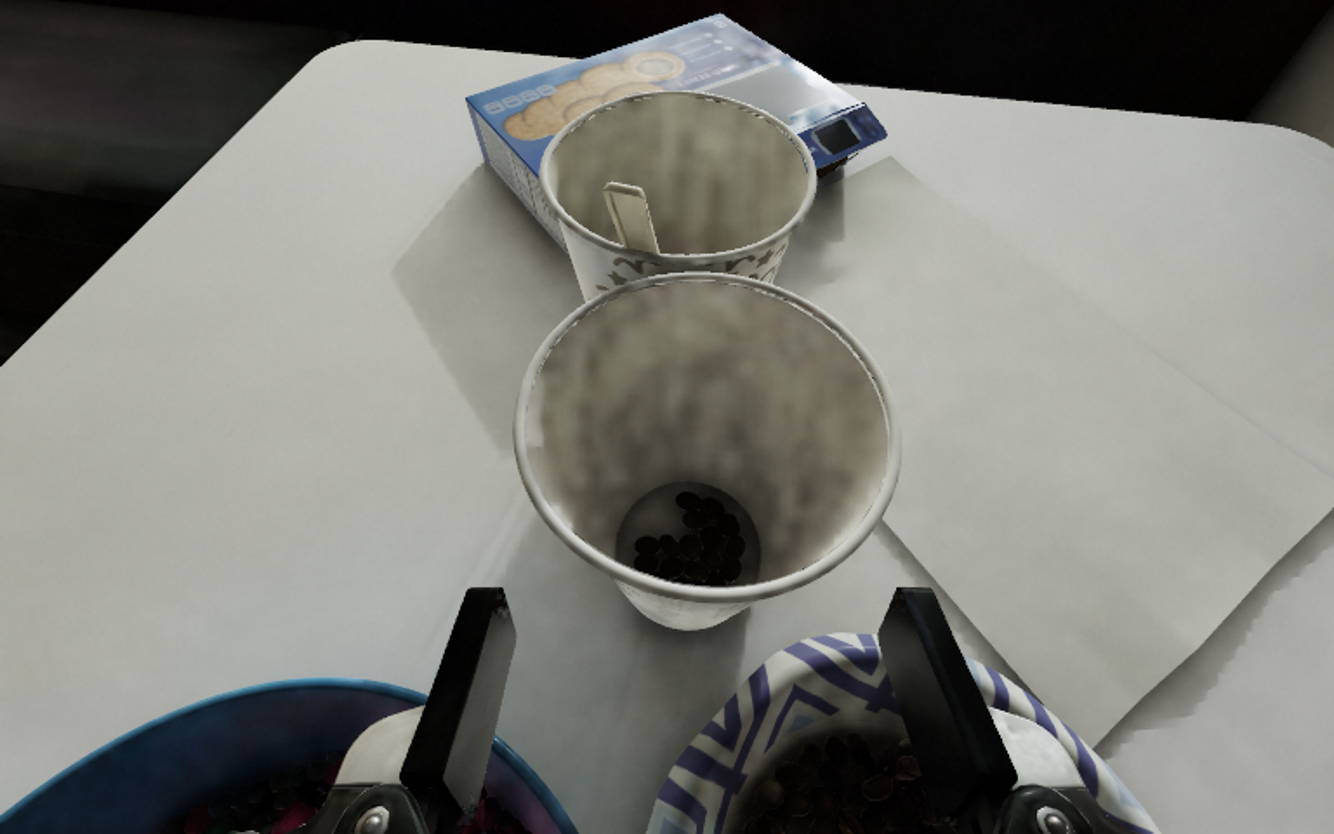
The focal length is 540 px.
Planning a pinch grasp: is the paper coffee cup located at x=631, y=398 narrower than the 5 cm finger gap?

No.

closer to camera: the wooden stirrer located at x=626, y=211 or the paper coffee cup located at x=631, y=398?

The wooden stirrer.

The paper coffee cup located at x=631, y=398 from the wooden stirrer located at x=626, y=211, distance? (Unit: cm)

6.6 cm.

